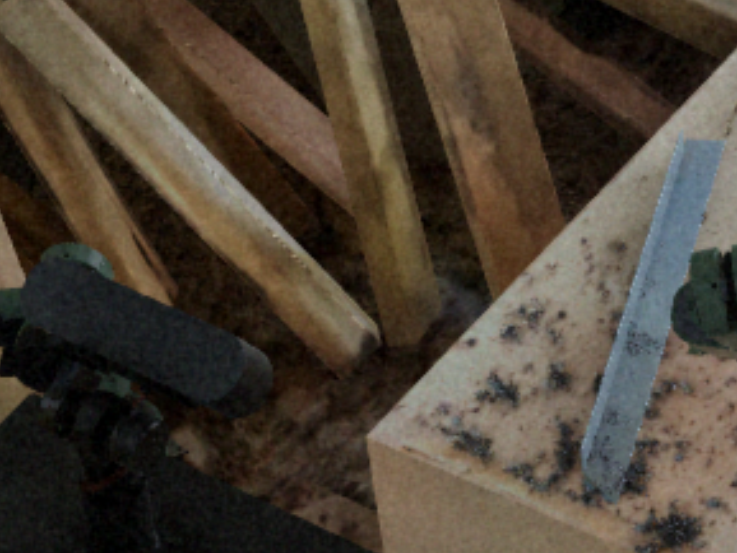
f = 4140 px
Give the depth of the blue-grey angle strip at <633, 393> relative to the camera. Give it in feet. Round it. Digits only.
10
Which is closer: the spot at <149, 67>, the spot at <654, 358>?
spot at <654, 358>
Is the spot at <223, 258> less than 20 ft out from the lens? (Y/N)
Y.
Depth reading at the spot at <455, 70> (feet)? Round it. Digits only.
11
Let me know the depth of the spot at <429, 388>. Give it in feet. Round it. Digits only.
10
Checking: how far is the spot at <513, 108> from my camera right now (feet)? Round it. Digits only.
11
